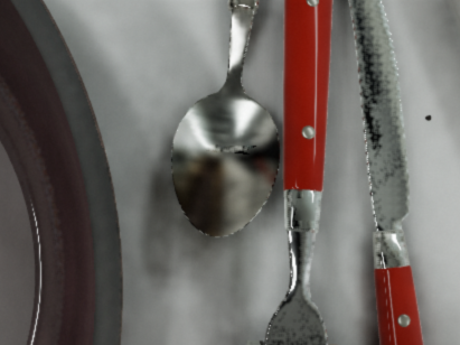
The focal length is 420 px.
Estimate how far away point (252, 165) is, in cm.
16.6
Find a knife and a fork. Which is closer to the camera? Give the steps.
Knife: pixel (376, 71), depth ≈ 17.0 cm
Fork: pixel (285, 341), depth ≈ 14.8 cm
Depths: 14.8 < 17.0
Closer to the camera: fork
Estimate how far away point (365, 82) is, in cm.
17.0
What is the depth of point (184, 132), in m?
0.17
